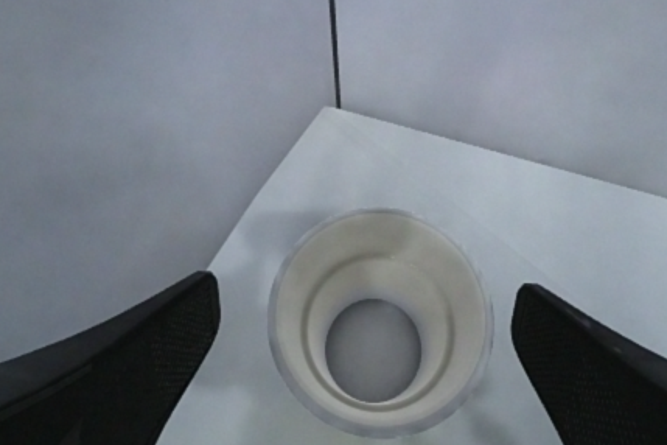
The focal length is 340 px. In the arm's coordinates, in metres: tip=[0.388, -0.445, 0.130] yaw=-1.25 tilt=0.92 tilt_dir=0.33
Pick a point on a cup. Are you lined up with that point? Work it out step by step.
Cup: pixel (406, 316)
Where the gripper would land if it went straight down: (364, 344)
Offset right in the image ≈ 0.021 m
Offset up in the image ≈ 0.014 m
Image right, in the arm's axes = (cos(yaw), sin(yaw)) = (cos(-1.25), sin(-1.25)) = (0.315, -0.949)
Image up, in the arm's axes = (-sin(yaw), cos(yaw)) = (0.949, 0.315)
Move = offset right × image right + offset up × image up = 0.021 × (0.315, -0.949) + 0.014 × (0.949, 0.315) = (0.020, -0.016) m
New position = tip + move = (0.388, -0.445) + (0.020, -0.016) = (0.408, -0.461) m
Length of the move = √(0.020² + (-0.016)²) = 0.026 m
Lined up (within 0.02 m)? 0.026 ≥ 0.02, so no
